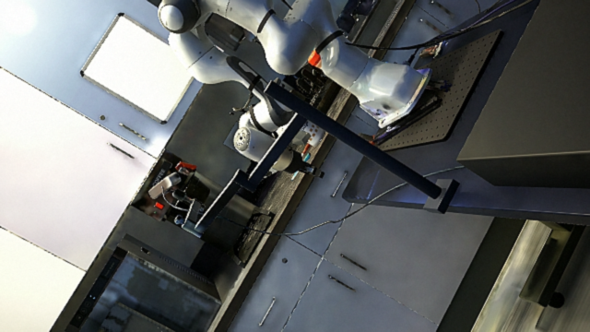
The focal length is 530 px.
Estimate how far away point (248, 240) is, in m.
1.975
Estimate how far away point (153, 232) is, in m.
2.294
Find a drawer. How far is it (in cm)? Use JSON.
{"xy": [259, 302], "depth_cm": 178.5}
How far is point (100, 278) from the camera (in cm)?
172.0
